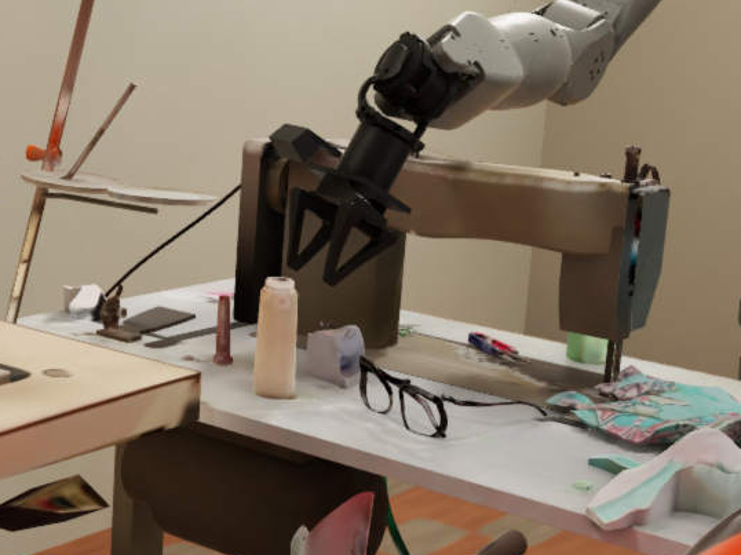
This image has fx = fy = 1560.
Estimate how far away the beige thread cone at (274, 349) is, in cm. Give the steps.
Actual size ≈ 11.9 cm
Endpoints: (272, 399), (279, 276)
Apparent size = √((279 - 272)² + (399 - 276)²) = 123 px
Distance from the camera = focal length · actual size / apparent size = 1560 · 11.9 / 123 = 150.9 cm
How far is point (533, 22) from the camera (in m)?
1.706
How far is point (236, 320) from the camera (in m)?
1.829
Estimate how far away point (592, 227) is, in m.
1.530
